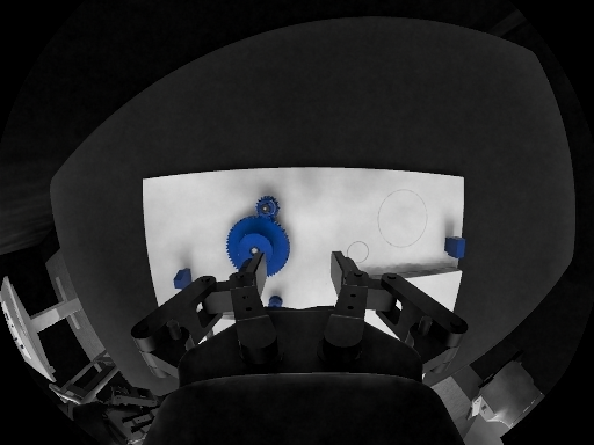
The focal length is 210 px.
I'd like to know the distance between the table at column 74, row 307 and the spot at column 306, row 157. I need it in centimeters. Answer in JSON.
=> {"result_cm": 156.7}
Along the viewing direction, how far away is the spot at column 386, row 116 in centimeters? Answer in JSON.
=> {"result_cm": 19.7}
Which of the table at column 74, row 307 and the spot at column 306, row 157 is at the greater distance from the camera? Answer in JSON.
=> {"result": "table at column 74, row 307"}
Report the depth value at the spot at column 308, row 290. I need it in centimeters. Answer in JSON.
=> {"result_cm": 21.4}
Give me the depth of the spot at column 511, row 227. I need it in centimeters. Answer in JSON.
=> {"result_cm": 21.0}
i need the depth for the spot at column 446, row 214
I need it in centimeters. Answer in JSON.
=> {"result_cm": 20.3}
